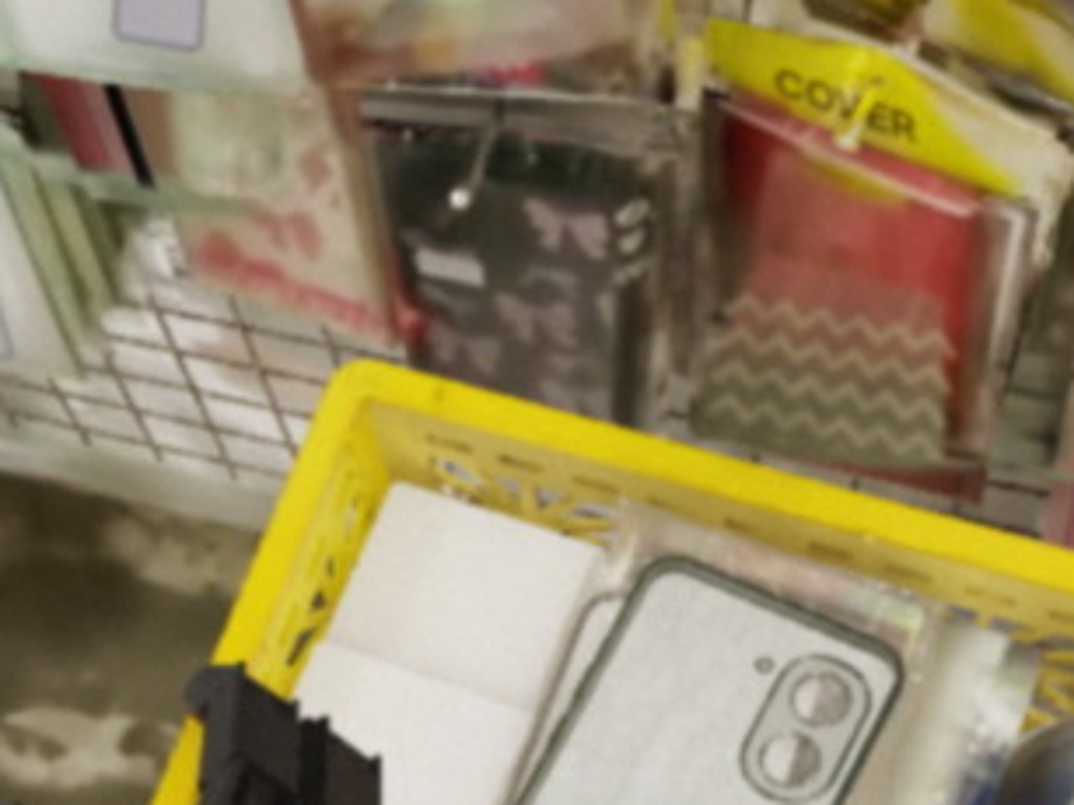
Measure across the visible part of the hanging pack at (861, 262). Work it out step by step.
True size ≈ 10.9 cm
Endpoints: (693, 229), (1024, 295)
Size in pixels = √((1024 − 693)² + (295 − 229)²) = 338 px
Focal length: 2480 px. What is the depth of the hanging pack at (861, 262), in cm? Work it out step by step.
Distance = focal length × true size ÷ size in pixels = 2480 × 10.9 ÷ 338 = 80.0 cm
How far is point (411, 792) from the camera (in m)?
0.76
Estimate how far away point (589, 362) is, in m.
0.86
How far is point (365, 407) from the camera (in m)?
0.78
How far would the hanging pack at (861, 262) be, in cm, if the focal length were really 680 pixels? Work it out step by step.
Distance = focal length × true size ÷ size in pixels = 680 × 10.9 ÷ 338 = 21.9 cm
